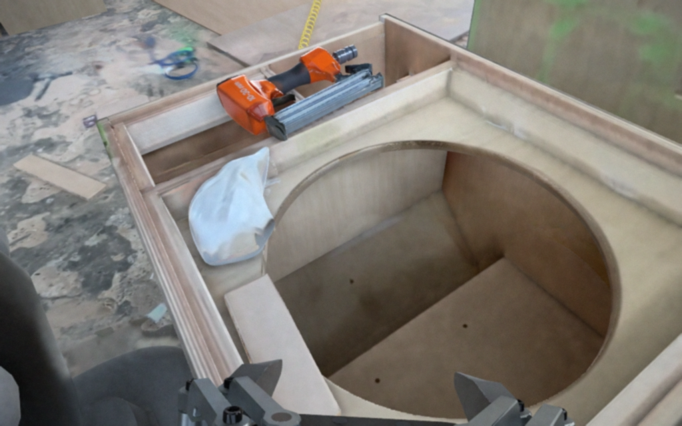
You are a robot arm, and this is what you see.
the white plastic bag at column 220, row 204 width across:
98mm
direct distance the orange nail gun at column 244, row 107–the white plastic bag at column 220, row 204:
170mm
